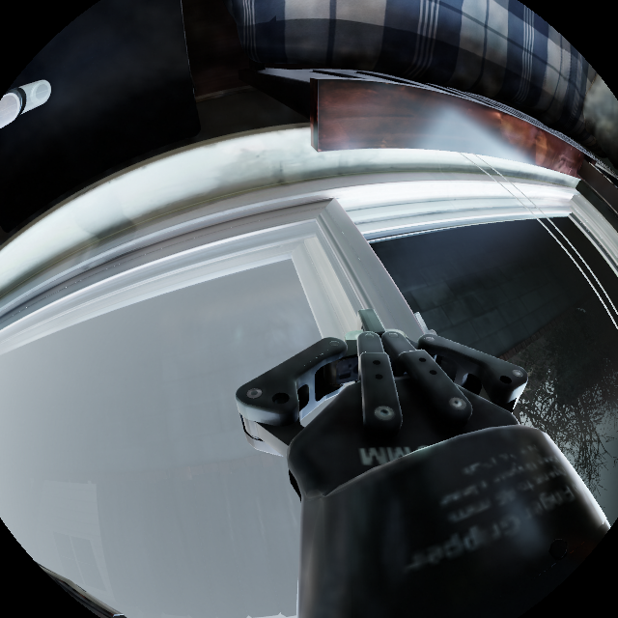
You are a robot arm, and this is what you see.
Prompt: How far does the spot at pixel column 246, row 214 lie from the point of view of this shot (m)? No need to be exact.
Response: Roughly 0.25 m from the viewpoint.

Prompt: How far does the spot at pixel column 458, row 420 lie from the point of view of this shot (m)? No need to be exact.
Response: Roughly 0.06 m from the viewpoint.

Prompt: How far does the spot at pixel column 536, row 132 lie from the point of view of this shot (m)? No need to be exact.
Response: Roughly 0.19 m from the viewpoint.

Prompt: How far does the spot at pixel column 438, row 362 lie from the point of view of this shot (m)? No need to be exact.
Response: Roughly 0.12 m from the viewpoint.

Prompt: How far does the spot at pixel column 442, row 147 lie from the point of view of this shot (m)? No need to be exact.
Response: Roughly 0.20 m from the viewpoint.

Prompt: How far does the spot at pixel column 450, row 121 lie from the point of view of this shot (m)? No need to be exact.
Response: Roughly 0.18 m from the viewpoint.

